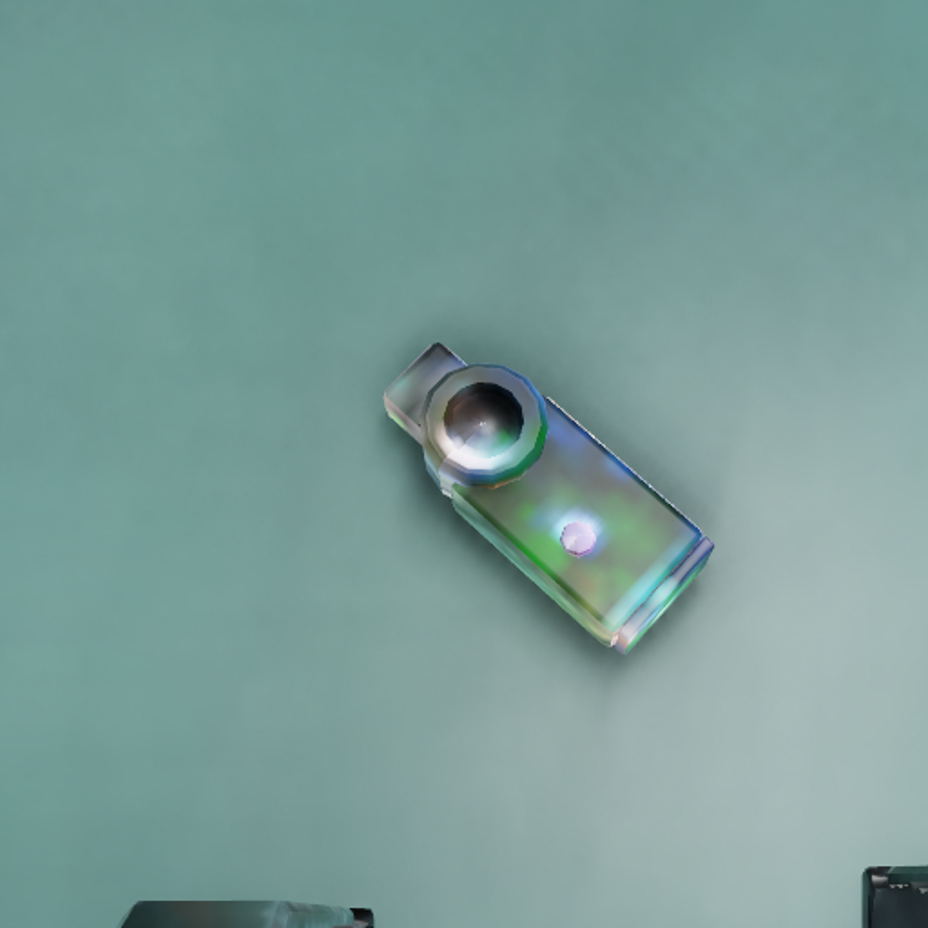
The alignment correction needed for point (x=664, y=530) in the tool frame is 0.3 in to the right and 0.5 in up.
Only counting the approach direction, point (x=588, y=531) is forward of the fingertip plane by 2.1 in.
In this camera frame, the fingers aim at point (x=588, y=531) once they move up.
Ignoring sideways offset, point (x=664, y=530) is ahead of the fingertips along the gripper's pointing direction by 2.2 in.
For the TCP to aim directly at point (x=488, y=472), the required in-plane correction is 0.3 in to the left and 0.7 in up.
